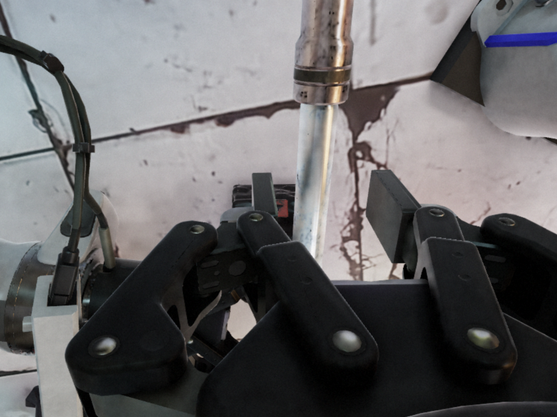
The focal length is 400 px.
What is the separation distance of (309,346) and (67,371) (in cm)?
18.4

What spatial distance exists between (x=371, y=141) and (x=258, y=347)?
0.369 meters

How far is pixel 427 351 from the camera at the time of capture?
8.4 centimetres

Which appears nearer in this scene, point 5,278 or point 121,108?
point 5,278

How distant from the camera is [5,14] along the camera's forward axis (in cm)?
33.1

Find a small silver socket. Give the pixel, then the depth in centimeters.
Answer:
(331,26), 14.4 centimeters

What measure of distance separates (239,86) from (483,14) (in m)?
0.213

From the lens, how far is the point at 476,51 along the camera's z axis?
0.370m

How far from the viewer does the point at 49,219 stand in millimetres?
424

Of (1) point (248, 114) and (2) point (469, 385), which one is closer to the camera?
(2) point (469, 385)

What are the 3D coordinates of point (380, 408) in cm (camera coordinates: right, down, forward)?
(1.8, 3.5, 7.2)

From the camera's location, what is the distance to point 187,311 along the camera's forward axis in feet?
0.394

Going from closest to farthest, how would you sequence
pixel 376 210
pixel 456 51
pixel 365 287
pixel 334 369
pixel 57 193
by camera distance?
pixel 334 369 → pixel 365 287 → pixel 376 210 → pixel 456 51 → pixel 57 193

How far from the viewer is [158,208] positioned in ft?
1.419

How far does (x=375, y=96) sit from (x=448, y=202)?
15.5 cm

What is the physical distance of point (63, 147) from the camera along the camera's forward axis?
38.9 cm

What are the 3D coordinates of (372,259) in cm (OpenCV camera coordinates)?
(11.1, 6.2, 49.5)

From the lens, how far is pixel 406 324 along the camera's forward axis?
0.297ft
